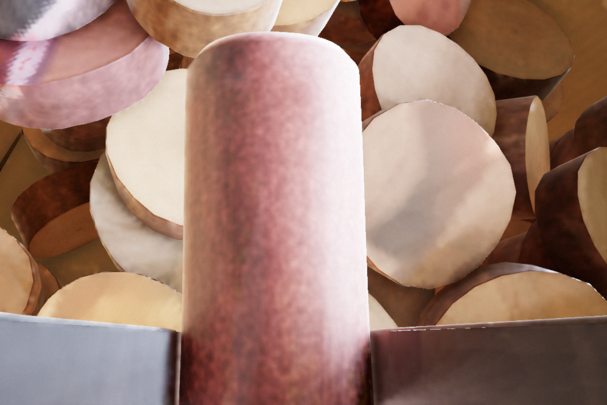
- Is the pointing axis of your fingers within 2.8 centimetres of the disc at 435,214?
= no
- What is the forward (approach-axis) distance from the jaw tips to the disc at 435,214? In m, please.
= 0.076
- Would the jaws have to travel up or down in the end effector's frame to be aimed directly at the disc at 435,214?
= down
